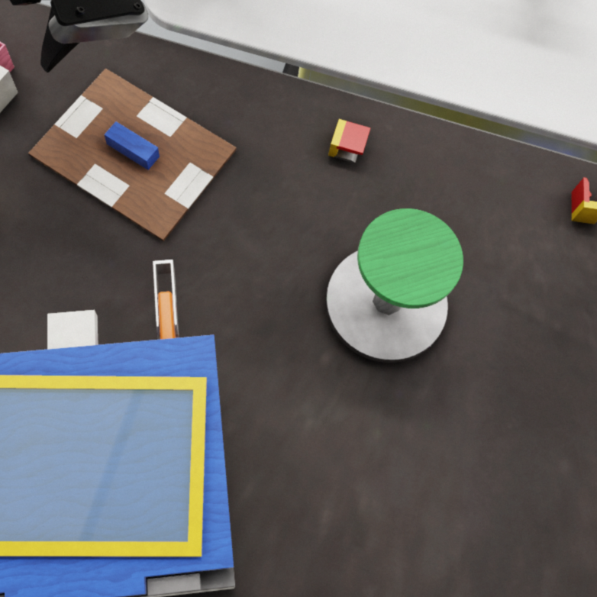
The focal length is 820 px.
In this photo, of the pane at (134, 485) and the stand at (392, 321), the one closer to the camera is the pane.
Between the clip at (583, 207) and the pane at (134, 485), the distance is 42.0 cm.
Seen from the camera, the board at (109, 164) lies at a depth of 67.4 cm.
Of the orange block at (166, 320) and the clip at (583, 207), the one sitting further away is the clip.
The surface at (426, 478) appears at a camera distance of 61.1 cm.
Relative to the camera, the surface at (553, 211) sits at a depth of 69.6 cm.
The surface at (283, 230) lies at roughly 67.1 cm from the camera.
